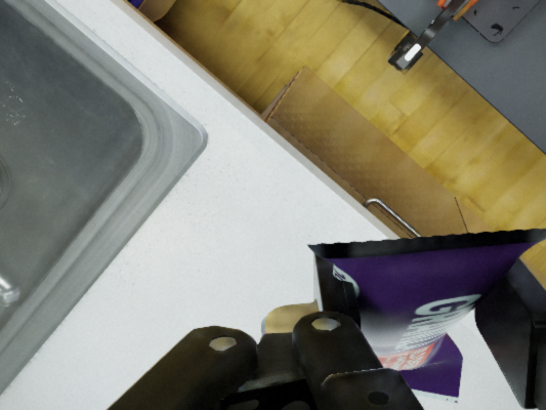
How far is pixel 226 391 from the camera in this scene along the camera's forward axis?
11.2 centimetres

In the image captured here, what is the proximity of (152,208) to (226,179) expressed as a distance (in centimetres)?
9.8

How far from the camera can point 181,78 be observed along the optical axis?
764mm

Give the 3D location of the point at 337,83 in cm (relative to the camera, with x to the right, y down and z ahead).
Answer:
(14.8, -27.9, 159.3)

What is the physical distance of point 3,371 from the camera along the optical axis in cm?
91.9

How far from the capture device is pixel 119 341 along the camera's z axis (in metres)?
0.885

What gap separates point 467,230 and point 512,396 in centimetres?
53.6

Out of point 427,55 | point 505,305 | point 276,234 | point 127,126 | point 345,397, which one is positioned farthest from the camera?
point 427,55

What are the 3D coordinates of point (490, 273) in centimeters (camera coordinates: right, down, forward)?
(4.5, 1.4, 14.3)

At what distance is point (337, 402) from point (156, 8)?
1.382 meters

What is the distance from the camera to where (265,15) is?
156.6 centimetres

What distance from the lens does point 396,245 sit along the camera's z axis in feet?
0.444

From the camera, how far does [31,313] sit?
2.925ft

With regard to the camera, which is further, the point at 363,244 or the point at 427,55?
the point at 427,55

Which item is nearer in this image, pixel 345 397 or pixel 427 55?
pixel 345 397

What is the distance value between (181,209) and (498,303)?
680 millimetres

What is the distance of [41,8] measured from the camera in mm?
756
